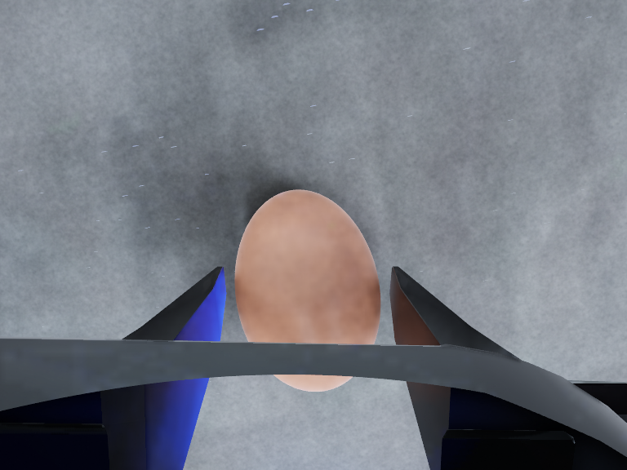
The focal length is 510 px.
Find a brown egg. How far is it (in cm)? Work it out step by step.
Position in the image: (313, 245)
Endpoints: (235, 267), (375, 267)
Span in pixels = 375 - 235 = 140 px
True span ≈ 4.0 cm
Distance from the camera = focal length × true span / span in pixels = 510 × 4.0 / 140 = 14.6 cm
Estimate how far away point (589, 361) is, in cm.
18.0
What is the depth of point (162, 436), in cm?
11.0
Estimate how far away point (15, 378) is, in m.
0.017
